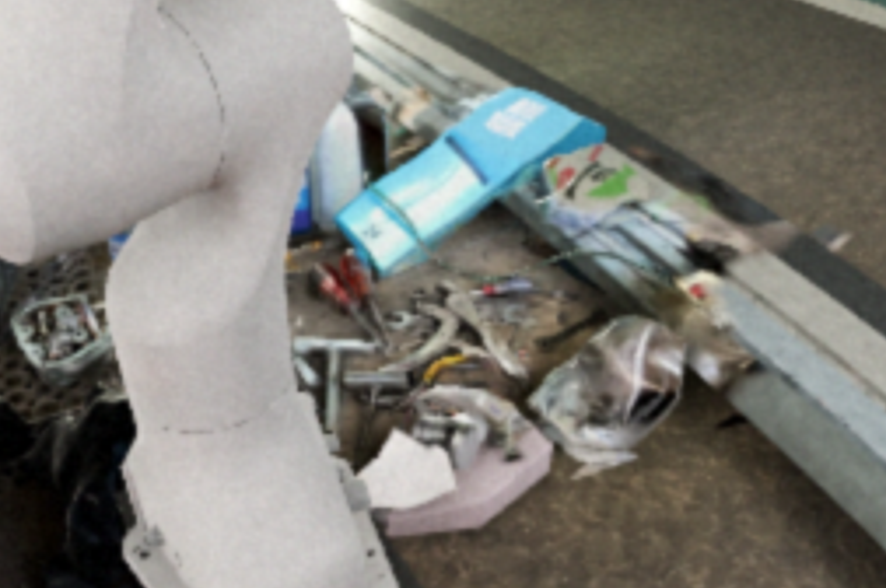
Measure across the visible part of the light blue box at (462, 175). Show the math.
Real span ≈ 35.2 cm
Edges: (356, 248), (563, 107)
Span in pixels = √((563 − 356)² + (248 − 107)²) = 250 px
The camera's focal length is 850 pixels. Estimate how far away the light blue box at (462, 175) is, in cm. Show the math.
Distance from the camera = focal length × real span ÷ span in pixels = 850 × 35.2 ÷ 250 = 119.7 cm
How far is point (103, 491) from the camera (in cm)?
73.0
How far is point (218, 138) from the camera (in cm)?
41.4
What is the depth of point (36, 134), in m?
0.35
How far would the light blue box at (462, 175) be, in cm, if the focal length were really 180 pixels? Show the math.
Distance from the camera = focal length × real span ÷ span in pixels = 180 × 35.2 ÷ 250 = 25.3 cm
